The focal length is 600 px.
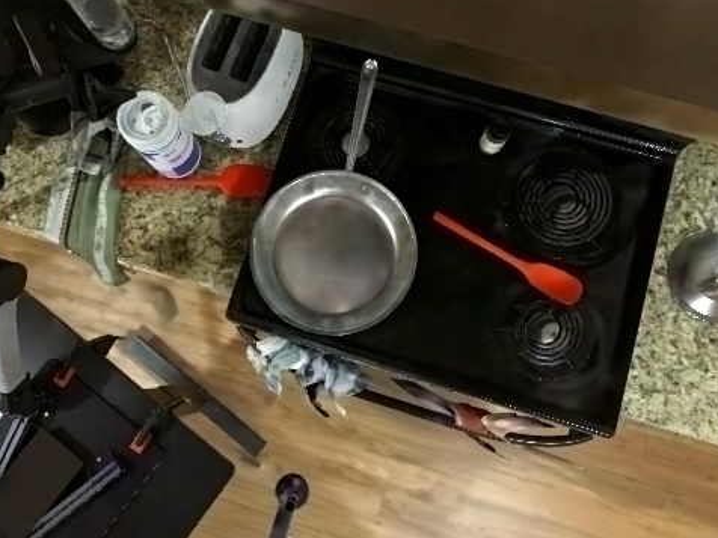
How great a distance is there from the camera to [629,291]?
46.80 inches

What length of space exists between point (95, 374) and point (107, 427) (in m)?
0.107

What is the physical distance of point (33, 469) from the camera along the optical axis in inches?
44.26

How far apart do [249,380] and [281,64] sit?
121.4 cm

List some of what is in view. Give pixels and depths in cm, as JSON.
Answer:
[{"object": "green dish towel", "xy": [97, 183], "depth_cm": 126.0}, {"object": "white container", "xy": [172, 136], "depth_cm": 109.0}, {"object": "steel lid", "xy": [703, 288], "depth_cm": 123.1}, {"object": "steel frying pan", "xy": [337, 235], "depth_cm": 117.9}, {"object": "oven door", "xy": [306, 360], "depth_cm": 122.0}, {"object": "stove coil", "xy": [564, 201], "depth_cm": 120.1}]

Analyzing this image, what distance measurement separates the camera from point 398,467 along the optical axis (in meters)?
2.007

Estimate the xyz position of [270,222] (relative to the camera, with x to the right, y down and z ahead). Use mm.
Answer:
(-173, -91, 1167)

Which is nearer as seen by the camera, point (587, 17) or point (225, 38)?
point (587, 17)

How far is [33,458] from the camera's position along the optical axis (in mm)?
1127

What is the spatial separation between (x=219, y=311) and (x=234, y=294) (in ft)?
3.088

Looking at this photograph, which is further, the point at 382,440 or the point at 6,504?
the point at 382,440

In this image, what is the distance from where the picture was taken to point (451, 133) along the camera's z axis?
1.232 metres

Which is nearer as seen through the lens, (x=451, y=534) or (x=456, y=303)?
(x=456, y=303)

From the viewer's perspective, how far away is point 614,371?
116.4cm

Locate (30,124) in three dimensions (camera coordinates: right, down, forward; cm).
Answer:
(-69.5, -30.7, 123.4)

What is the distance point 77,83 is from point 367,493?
1566 millimetres

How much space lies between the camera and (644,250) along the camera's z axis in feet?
3.923

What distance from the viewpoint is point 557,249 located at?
3.928 feet
